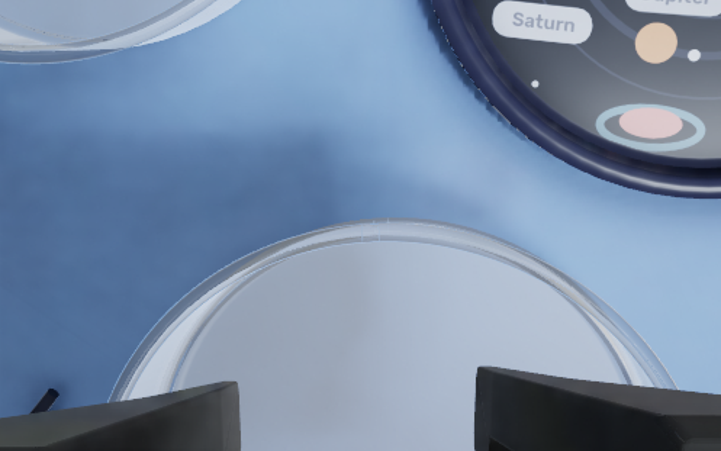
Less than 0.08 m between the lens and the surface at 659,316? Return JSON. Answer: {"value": false}
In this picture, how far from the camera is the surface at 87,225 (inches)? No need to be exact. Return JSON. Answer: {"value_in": 8}
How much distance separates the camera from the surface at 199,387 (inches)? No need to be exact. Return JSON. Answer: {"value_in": 5}
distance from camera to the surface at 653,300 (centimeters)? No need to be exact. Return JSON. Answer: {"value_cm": 18}
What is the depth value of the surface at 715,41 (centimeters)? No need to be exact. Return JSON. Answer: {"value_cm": 17}
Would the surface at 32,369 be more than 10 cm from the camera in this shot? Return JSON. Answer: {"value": true}
